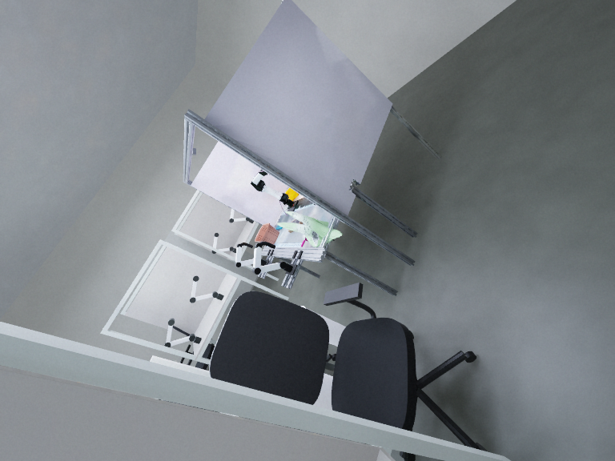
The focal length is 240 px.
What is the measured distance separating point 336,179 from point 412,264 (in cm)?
87.1

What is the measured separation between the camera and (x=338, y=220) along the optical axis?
1587 mm

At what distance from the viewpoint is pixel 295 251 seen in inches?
71.43

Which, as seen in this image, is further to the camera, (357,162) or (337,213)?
(357,162)

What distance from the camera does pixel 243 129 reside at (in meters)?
1.297

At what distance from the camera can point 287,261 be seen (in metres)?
2.668

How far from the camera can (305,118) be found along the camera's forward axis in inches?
58.40

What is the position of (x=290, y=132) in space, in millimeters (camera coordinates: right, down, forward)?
(-102, -583, 1429)

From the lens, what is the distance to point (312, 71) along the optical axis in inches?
60.12

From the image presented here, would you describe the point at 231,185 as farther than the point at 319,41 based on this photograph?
Yes

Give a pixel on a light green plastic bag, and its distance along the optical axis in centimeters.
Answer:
[315, 226], 154.9 centimeters

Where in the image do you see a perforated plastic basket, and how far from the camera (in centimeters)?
(271, 233), 234.5 centimeters

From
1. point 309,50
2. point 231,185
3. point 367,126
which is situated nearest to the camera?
point 309,50

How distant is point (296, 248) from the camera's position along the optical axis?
6.110 ft

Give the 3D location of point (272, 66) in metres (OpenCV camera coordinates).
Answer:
(-0.203, -0.957, 1.399)

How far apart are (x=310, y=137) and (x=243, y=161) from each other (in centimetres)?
128.6

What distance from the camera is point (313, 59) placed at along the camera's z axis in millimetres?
1535

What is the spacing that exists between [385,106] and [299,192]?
40.71 inches

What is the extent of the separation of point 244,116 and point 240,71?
246 millimetres
